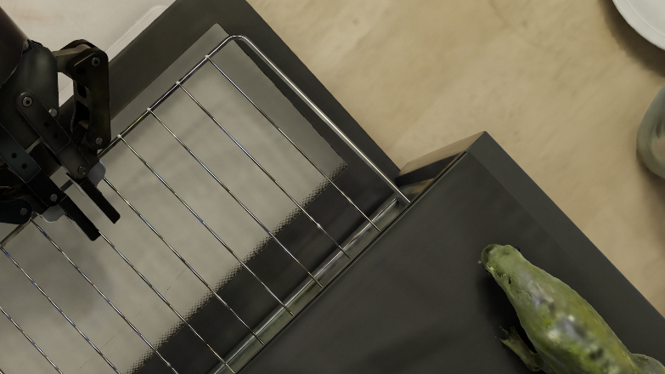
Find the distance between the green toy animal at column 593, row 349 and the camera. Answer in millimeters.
798 millimeters or so.
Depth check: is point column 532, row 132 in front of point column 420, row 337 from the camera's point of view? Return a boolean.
False
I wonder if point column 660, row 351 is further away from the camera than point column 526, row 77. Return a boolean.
False
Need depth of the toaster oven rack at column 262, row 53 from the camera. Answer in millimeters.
Around 995 millimeters.
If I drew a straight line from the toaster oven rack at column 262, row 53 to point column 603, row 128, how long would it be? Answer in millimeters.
~246 millimeters
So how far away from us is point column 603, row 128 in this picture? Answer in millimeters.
I'd estimate 1087 millimeters.
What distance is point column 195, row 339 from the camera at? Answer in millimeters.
Estimated at 1009 millimeters.
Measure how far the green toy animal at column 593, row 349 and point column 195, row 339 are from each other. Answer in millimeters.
My estimate is 299 millimeters.
